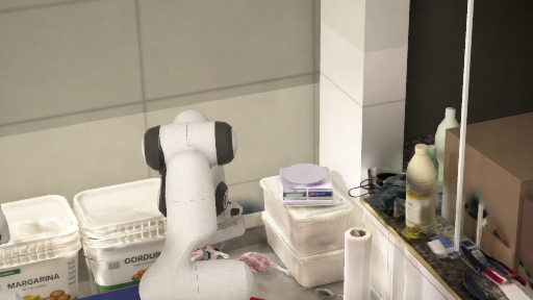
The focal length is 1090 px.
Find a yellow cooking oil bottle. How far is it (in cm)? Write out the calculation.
Pixel: (421, 201)
Endpoints: (421, 154), (421, 237)
Apparent span = 237 - 154 = 83 px
Actual span ≈ 24.0 cm
Distance from the camera = focal length * actual span / apparent span = 1090 * 24.0 / 83 = 315.2 cm
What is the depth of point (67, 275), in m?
3.026
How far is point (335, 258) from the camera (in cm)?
325.1
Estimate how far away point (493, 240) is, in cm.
289.4
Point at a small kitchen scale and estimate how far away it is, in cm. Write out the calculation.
Pixel: (304, 189)
Endpoints: (280, 184), (332, 184)
Apparent span = 332 - 280 = 52 px
Actual span ≈ 15.6 cm
Distance from the camera = focal length * actual span / apparent span = 1090 * 15.6 / 52 = 327.0 cm
